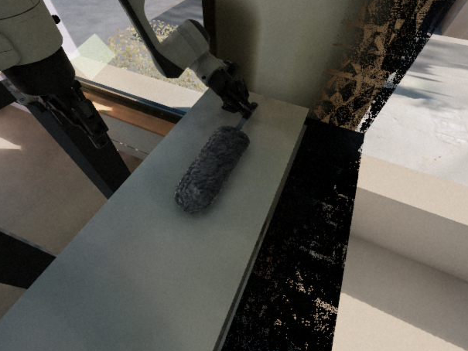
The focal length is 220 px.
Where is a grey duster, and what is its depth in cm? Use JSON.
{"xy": [204, 185], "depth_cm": 55.0}
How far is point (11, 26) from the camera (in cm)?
22.6
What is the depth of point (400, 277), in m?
1.450
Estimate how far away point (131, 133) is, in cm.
157.4
